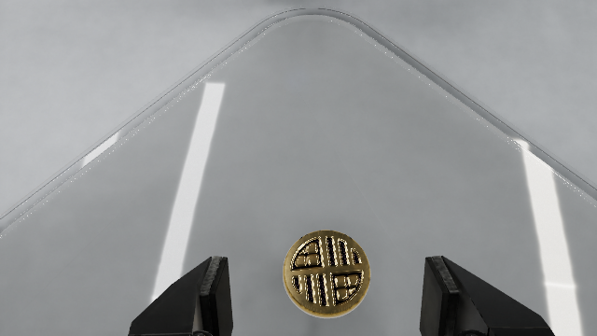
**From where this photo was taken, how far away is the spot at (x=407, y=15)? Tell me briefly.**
Maybe 30.2 centimeters.

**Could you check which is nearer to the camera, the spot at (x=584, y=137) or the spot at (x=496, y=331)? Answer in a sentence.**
It looks like the spot at (x=496, y=331) is nearer.

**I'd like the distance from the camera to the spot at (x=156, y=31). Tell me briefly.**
29.7 centimeters from the camera.

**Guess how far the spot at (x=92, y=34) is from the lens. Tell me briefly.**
29.6 centimeters.

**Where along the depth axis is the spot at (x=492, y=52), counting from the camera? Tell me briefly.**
29.0 centimeters.

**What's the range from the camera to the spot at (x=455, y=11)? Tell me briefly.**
Roughly 30.3 centimeters.

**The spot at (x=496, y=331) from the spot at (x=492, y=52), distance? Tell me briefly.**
Looks like 20.8 centimeters.

